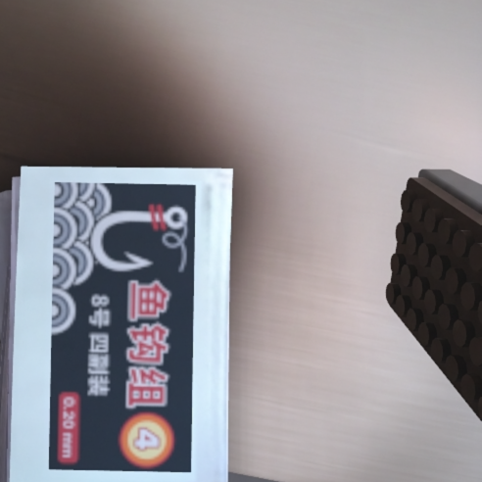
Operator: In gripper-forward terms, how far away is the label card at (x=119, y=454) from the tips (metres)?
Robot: about 0.008 m
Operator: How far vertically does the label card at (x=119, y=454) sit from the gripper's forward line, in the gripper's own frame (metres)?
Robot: 0.055 m down
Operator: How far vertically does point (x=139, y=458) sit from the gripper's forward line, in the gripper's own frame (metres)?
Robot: 0.056 m down
